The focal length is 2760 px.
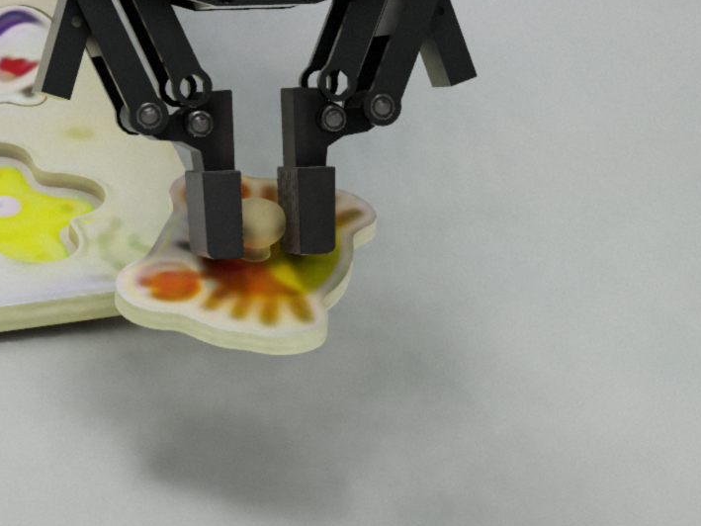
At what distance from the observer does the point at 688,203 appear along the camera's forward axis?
2.206ft

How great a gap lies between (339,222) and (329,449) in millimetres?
48

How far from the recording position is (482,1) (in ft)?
2.474

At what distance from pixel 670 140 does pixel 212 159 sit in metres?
0.195

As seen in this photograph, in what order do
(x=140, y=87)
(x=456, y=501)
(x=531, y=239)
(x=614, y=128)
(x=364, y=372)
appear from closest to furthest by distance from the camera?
(x=140, y=87) < (x=456, y=501) < (x=364, y=372) < (x=531, y=239) < (x=614, y=128)

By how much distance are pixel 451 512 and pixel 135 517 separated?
64 millimetres

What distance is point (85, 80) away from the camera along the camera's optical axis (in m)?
0.677

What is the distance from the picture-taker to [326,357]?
1.981 feet

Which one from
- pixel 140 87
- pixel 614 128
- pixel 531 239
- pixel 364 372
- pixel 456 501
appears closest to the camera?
pixel 140 87

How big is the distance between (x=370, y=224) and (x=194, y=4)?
0.059m

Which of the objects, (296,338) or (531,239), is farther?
(531,239)

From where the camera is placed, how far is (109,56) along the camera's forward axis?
526 millimetres

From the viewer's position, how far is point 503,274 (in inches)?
25.12

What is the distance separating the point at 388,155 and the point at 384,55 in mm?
140

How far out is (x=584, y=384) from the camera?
0.603 meters

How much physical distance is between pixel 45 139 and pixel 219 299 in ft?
0.420

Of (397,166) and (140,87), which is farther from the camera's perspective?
(397,166)

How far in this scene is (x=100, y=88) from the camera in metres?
0.674

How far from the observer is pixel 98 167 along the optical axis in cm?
64.3

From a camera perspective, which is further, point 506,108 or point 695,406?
point 506,108

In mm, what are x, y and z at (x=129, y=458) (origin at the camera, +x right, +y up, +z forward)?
(-46, -40, 567)

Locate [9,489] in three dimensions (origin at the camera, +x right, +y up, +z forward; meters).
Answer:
(-0.069, -0.046, 0.555)

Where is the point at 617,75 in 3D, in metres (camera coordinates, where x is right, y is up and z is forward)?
(0.070, 0.049, 0.725)
